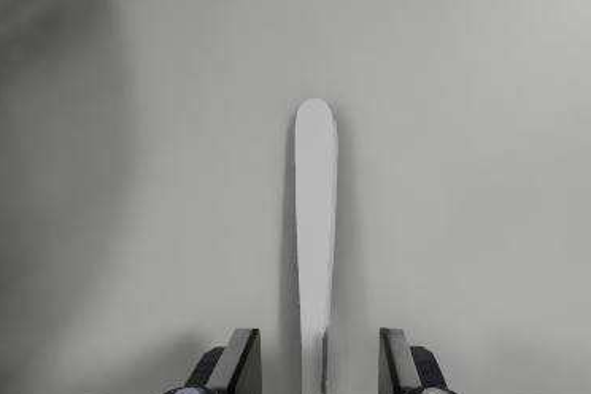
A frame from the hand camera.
> How long is a straight line from the fingertips to the spot at pixel [305, 302]? Measure in centimetres.
2.1 cm.
